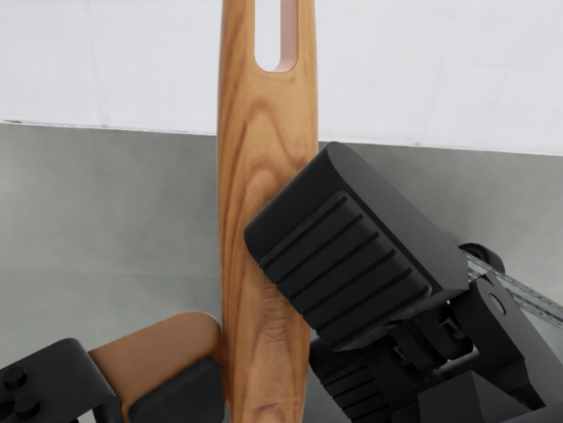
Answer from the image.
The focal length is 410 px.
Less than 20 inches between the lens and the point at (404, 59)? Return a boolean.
True
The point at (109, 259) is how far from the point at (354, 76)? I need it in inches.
36.6 inches
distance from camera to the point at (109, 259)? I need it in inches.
40.0 inches
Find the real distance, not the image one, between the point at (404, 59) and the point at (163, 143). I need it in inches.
28.9 inches
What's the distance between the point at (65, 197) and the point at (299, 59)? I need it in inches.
39.4 inches
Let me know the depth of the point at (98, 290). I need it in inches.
41.6 inches
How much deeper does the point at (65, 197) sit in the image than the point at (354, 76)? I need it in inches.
27.5 inches
